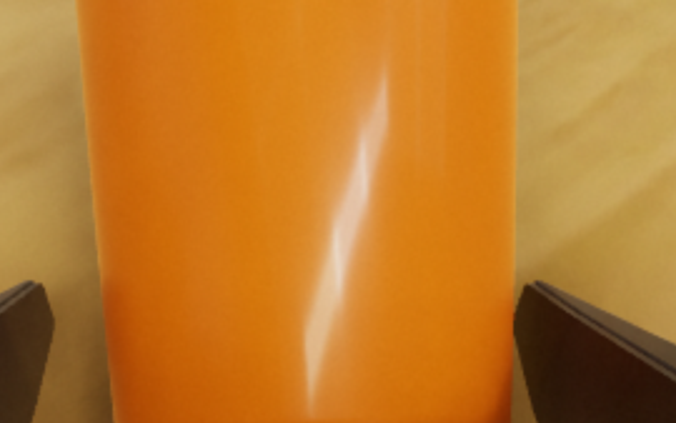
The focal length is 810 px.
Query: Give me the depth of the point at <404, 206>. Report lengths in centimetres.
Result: The distance between the lens and the point at <404, 206> is 9.9 cm.
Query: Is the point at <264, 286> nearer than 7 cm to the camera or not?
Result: No
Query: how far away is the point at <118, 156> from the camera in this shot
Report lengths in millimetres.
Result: Along the camera's viewing axis, the point at <118, 156> is 106 mm out.
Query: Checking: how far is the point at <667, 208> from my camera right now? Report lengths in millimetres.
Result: From where the picture was taken, the point at <667, 208> is about 161 mm away.
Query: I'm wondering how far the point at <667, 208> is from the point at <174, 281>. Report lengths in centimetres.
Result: The segment joining the point at <174, 281> and the point at <667, 208> has a length of 10.4 cm.
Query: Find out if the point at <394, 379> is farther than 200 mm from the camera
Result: No
